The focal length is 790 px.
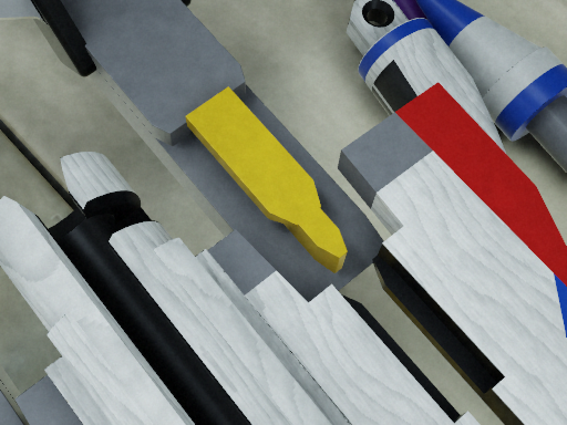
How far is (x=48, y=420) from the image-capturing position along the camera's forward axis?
0.195 metres

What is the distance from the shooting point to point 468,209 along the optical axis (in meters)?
0.219

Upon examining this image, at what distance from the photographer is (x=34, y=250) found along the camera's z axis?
0.176 metres

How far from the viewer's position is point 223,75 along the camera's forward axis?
23.7 cm

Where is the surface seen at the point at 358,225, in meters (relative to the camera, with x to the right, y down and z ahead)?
(0.022, 0.004, 0.230)

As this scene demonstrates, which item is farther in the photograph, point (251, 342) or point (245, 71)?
point (245, 71)

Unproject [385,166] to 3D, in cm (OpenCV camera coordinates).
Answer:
(2.9, -1.3, 22.2)

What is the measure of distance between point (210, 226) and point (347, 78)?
91 mm

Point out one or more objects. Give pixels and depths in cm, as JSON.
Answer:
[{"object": "wing", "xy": [486, 246], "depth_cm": 21.4}]

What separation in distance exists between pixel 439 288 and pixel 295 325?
0.039m

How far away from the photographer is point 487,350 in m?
0.202

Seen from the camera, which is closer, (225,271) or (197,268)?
(197,268)

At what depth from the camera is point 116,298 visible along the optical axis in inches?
7.84

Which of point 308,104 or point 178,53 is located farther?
point 308,104

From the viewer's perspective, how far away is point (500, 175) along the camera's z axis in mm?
225

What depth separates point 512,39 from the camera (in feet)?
1.058

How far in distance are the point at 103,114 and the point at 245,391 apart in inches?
8.01

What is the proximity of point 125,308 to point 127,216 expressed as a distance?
0.076 ft
